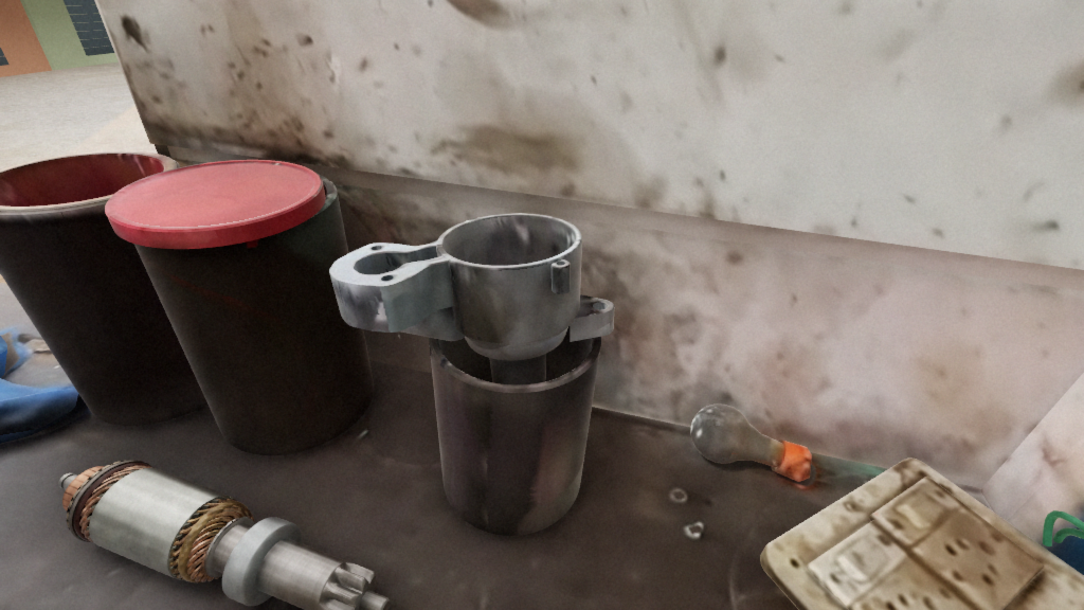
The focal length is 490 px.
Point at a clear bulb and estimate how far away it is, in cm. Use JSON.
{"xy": [729, 430], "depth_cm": 33.8}
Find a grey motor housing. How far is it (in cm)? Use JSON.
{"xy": [493, 285], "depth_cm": 23.0}
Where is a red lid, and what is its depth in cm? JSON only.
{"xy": [216, 189], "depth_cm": 28.2}
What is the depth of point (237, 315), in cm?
28.0
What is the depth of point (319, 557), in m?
0.26
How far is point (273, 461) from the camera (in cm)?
34.4
